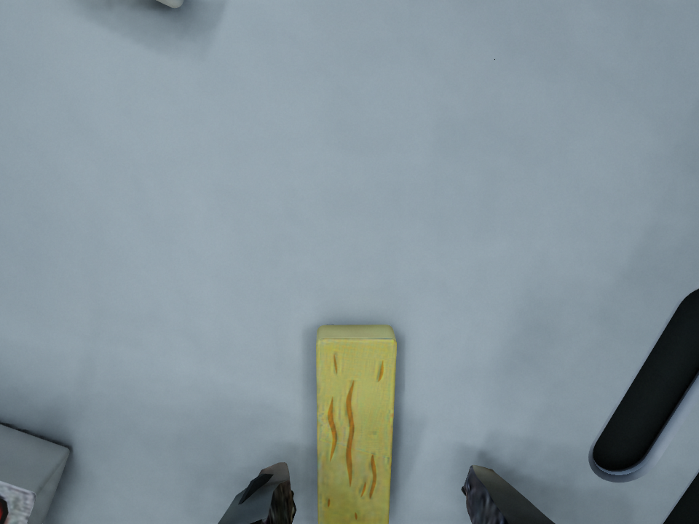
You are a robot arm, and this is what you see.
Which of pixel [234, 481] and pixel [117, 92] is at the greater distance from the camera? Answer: pixel [234, 481]
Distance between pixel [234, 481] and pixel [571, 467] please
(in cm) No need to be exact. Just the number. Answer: 13
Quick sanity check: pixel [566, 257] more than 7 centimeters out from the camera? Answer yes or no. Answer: Yes
